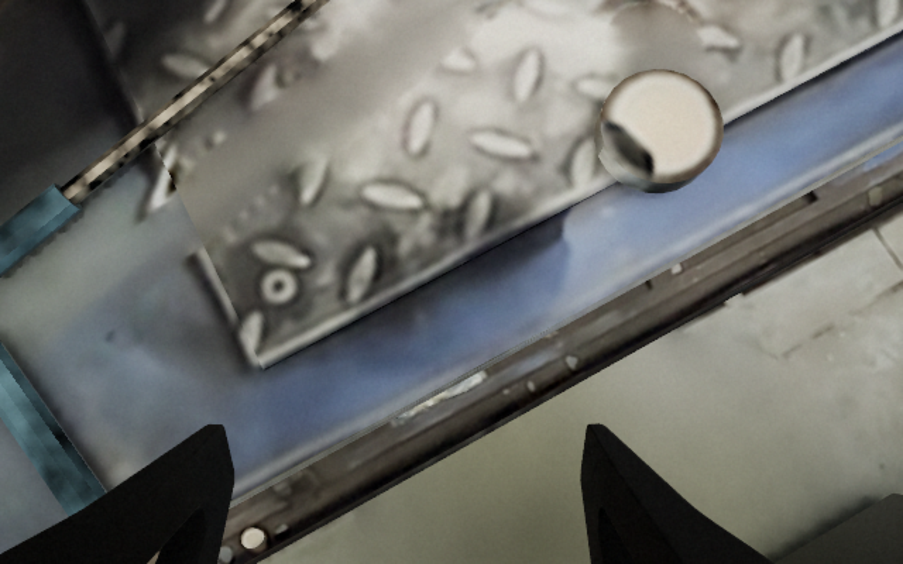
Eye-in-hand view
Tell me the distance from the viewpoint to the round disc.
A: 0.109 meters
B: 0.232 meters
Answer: B
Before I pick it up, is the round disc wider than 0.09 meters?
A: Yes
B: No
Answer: B
